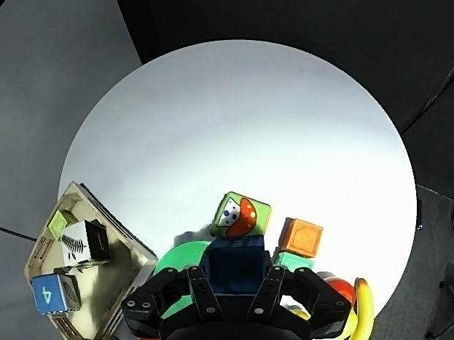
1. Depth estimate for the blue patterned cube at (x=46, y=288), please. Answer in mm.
Approximately 228 mm
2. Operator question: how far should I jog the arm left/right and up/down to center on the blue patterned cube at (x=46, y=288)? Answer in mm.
378 mm left, 138 mm down
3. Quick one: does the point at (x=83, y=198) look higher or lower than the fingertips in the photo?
Higher
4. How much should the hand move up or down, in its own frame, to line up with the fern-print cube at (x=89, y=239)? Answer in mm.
38 mm down
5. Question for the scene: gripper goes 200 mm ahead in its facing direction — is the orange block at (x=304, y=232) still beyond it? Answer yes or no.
No
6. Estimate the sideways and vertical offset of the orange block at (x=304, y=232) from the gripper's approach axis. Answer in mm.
111 mm right, 20 mm down
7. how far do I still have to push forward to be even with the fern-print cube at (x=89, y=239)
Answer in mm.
Approximately 92 mm
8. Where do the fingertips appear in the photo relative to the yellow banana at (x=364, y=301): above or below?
Above
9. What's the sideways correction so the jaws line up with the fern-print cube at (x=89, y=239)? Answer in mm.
269 mm left
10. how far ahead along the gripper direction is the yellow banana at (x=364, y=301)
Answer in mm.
Approximately 73 mm
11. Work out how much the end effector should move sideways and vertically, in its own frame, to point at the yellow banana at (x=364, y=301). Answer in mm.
232 mm right, 153 mm down
